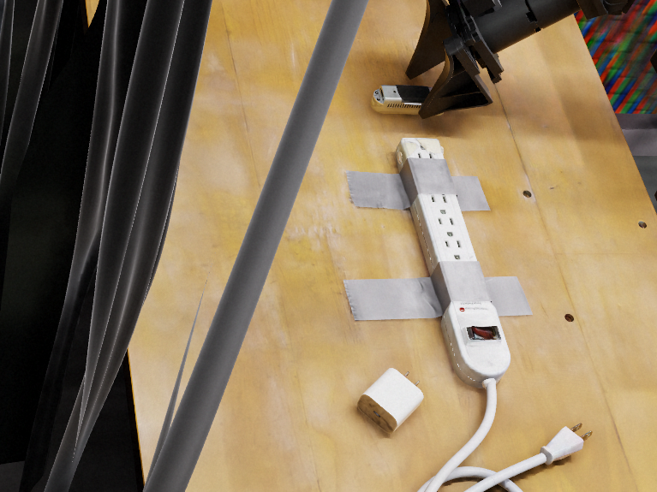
The distance between the lens and the surface at <181, 8> is 0.6m.
The white charging adapter located at <390, 407> lies at roughly 1.2m from the camera.
In this photo, of the duct tape located at <509, 299> and the surface at <152, 451>, the more distant one is the duct tape located at <509, 299>.
The white power strip located at <484, 364> has a depth from the camera of 1.2m.
